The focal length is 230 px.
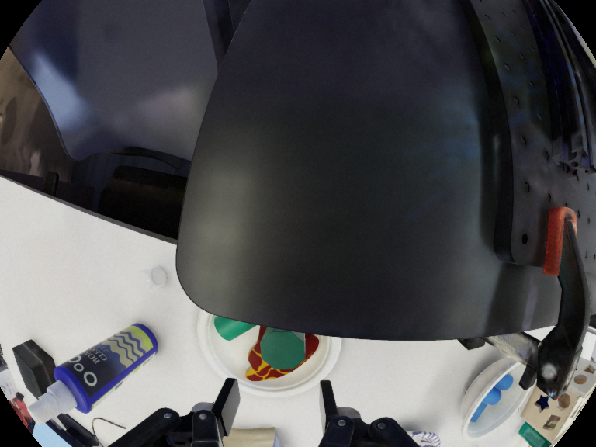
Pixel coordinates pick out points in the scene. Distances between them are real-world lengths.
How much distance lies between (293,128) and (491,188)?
10.1cm

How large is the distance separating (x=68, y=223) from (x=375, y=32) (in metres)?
0.431

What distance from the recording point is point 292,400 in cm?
23.1

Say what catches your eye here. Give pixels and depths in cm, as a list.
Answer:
- blue spray bottle [123,361]: 16.2 cm

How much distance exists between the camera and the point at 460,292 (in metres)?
0.088

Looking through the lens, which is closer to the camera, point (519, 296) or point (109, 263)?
point (519, 296)

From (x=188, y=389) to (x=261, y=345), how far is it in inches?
6.64

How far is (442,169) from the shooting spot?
89 mm

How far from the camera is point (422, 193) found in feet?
0.291

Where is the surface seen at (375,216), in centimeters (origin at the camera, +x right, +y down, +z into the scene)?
(3.1, -0.3, 8.9)

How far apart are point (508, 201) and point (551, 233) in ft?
0.123

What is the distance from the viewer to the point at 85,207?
0.945m

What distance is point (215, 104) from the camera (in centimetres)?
9.1

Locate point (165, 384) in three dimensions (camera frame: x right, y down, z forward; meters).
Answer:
(-0.182, 0.221, 0.232)

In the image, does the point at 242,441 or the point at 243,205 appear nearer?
the point at 243,205

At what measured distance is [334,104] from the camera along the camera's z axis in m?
0.090

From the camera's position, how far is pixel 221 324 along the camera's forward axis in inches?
8.01

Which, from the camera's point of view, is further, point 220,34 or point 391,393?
point 391,393
